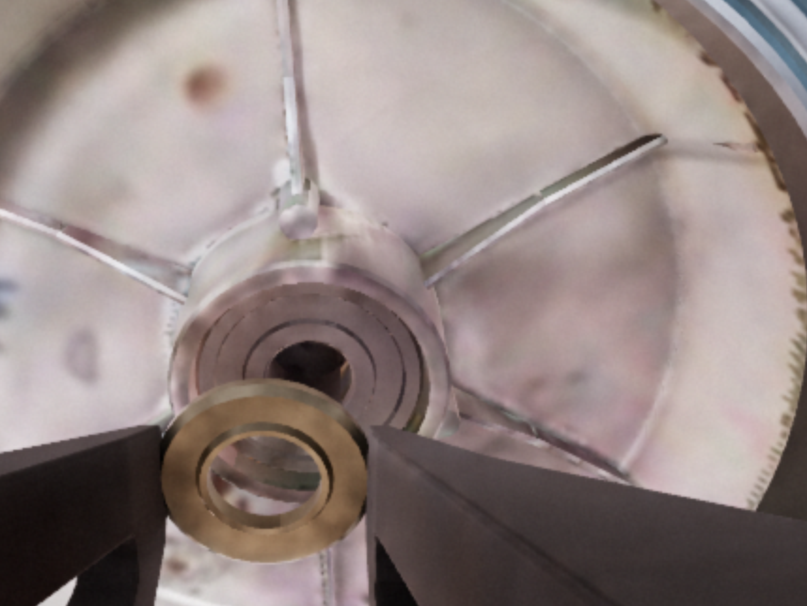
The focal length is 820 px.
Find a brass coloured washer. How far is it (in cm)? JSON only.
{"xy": [271, 413], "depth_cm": 9.1}
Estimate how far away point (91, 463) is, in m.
0.067
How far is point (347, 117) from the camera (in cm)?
11.4
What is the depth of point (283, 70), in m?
0.107
